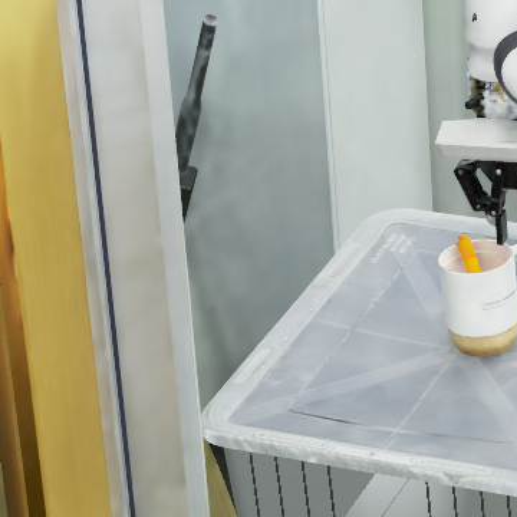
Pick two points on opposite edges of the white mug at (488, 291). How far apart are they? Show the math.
Physical size ≈ 13.7 cm
Edges: (488, 240), (488, 355)
Size in pixels = 355 - 240 = 115 px
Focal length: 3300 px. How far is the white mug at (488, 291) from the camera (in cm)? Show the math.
Distance from the camera = focal length × physical size / size in pixels = 3300 × 13.7 / 115 = 393.1 cm
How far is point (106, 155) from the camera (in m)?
3.429
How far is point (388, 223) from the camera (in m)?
4.171
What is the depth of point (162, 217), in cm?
344.8
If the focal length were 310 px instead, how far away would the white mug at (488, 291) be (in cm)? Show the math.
Distance from the camera = focal length × physical size / size in pixels = 310 × 13.7 / 115 = 36.9 cm
